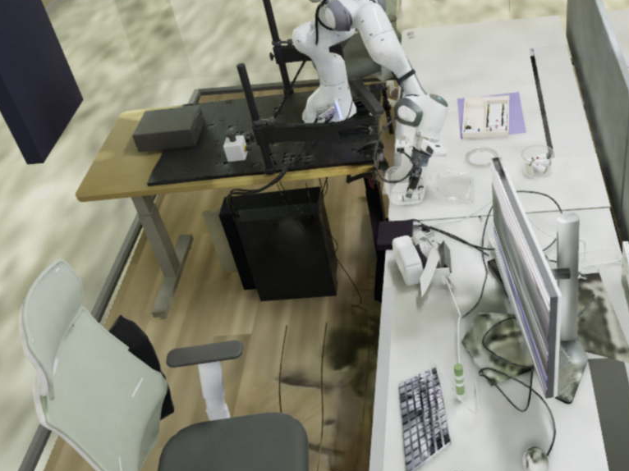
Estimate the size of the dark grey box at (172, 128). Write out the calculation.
Physical size ≈ 28.2 cm
Edges: (134, 132), (203, 125)
Size in the image = √((203 − 134)² + (132 − 125)²) = 69 px
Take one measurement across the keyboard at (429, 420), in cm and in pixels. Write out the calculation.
Physical size ≈ 11.8 cm
Edges: (401, 423), (446, 419)
Size in the image = √((446 − 401)² + (423 − 419)²) = 45 px
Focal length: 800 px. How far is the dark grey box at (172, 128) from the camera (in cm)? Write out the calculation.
Depth = focal length × physical size ÷ size in the image = 800 × 28.2 ÷ 69 = 327.0 cm
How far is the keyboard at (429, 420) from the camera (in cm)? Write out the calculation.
Depth = focal length × physical size ÷ size in the image = 800 × 11.8 ÷ 45 = 209.8 cm
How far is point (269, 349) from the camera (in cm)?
341.9
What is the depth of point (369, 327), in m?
3.45
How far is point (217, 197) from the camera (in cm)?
431.9
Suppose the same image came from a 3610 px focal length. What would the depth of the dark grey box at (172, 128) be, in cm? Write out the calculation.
Depth = focal length × physical size ÷ size in the image = 3610 × 28.2 ÷ 69 = 1475.4 cm
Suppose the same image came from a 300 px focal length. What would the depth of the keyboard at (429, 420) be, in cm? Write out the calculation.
Depth = focal length × physical size ÷ size in the image = 300 × 11.8 ÷ 45 = 78.7 cm
